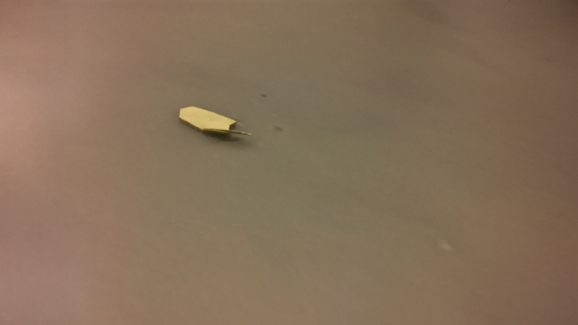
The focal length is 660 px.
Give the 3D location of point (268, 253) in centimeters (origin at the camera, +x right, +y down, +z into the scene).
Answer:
(-0.9, 4.0, 28.7)

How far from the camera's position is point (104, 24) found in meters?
0.431

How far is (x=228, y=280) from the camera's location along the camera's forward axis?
0.271m

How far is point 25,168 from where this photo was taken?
0.307 m

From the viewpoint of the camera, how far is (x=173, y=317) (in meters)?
0.252

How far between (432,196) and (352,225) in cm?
5.3

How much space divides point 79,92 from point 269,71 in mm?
117

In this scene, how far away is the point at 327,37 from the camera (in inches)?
18.32

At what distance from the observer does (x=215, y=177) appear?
32.2 cm

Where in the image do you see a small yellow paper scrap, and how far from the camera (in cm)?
[202, 120], 35.6 cm

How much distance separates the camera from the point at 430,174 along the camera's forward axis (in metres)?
0.353

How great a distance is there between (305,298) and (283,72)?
0.608 feet

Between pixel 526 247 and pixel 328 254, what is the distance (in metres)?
0.100

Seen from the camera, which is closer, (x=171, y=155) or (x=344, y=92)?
(x=171, y=155)

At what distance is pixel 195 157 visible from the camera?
0.333 meters

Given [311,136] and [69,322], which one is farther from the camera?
[311,136]

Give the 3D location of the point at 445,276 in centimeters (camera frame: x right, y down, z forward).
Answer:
(6.9, 5.1, 29.2)

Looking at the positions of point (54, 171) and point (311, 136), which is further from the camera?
point (311, 136)
